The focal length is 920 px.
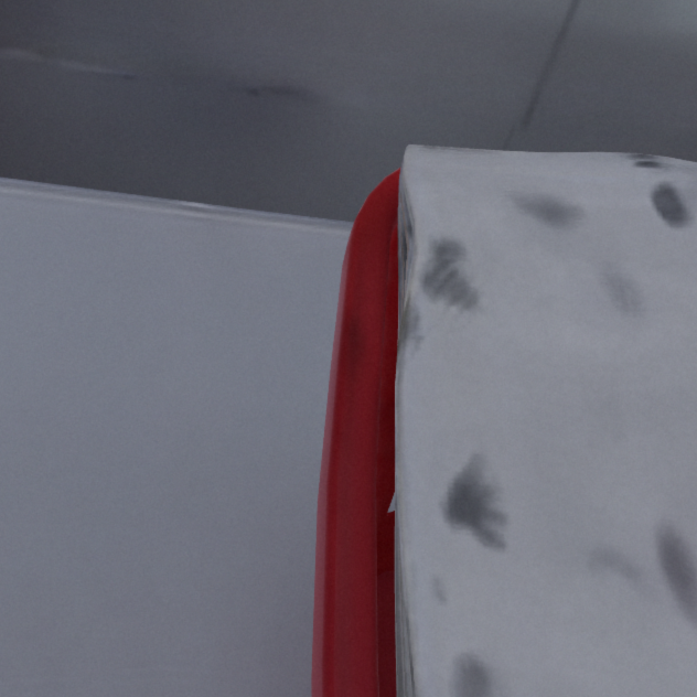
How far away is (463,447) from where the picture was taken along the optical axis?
0.707 ft

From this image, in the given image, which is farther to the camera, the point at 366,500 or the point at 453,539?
the point at 366,500

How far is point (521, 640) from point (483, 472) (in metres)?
0.039

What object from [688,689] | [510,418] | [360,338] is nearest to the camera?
[688,689]

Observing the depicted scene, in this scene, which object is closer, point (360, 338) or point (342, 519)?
point (342, 519)

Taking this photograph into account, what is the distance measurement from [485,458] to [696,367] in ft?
0.216

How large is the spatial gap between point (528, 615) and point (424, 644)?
0.025m

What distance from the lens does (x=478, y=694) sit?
0.183 metres

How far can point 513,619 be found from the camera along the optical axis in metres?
0.195

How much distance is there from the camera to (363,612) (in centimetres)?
21.1

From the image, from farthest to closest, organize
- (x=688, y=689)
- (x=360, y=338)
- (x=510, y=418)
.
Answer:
(x=360, y=338), (x=510, y=418), (x=688, y=689)

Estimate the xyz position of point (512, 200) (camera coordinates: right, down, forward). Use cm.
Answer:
(4.8, -4.3, 26.7)

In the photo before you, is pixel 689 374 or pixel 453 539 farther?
pixel 689 374

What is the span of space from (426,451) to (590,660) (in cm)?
5.7

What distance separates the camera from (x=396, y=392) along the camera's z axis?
22.2 centimetres

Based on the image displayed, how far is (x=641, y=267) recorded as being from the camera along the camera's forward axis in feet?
0.846

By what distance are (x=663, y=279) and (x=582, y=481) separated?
0.238ft

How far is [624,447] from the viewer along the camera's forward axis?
0.729 feet

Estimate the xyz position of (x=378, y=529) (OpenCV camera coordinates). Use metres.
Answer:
(0.015, 0.089, 0.450)

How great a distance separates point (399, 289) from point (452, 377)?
51 mm

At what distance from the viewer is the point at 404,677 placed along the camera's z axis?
19.8 cm

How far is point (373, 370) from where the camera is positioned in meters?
0.255

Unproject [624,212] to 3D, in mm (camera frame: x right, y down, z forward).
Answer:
(81, -40, 267)
